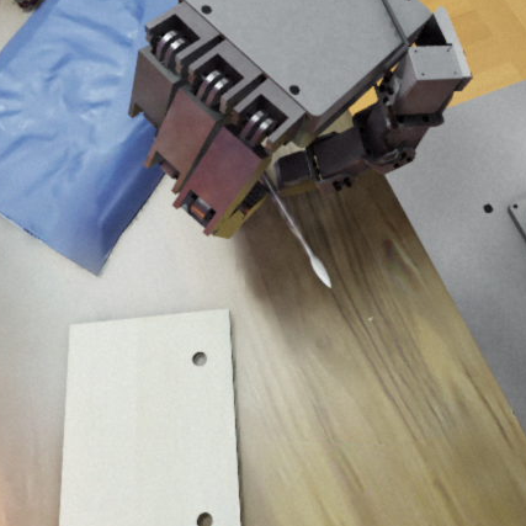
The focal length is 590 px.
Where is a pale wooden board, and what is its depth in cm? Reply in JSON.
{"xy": [122, 461], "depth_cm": 35.6}
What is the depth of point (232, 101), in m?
0.28
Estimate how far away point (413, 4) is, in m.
0.32
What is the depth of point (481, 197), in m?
0.81
